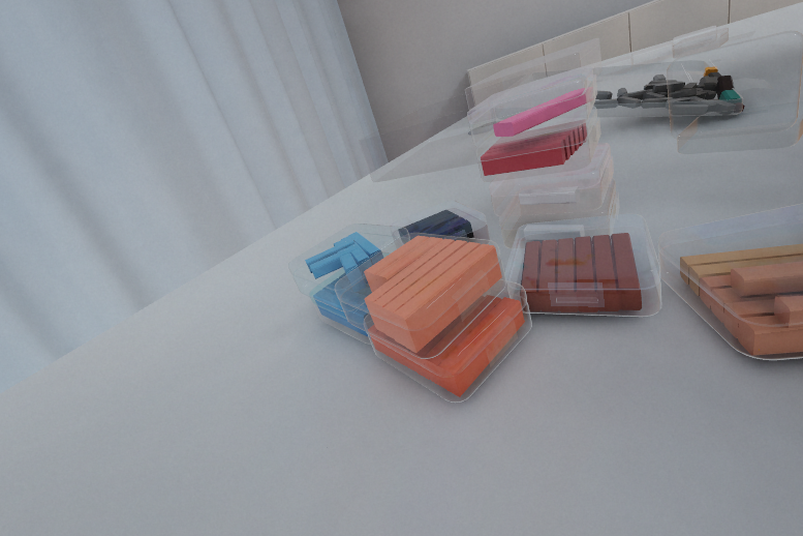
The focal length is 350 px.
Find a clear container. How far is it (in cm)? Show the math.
Position in the image: (720, 116)
Opposite edges: (735, 35), (744, 150)
Size in the image = sqrt((744 - 735)^2 + (150 - 35)^2) = 115 px
Actual size ≈ 6.8 cm
Distance from the camera = focal length * actual size / size in the image = 350 * 6.8 / 115 = 20.7 cm
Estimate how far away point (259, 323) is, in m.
0.233
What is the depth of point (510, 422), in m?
0.113
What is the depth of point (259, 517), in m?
0.113
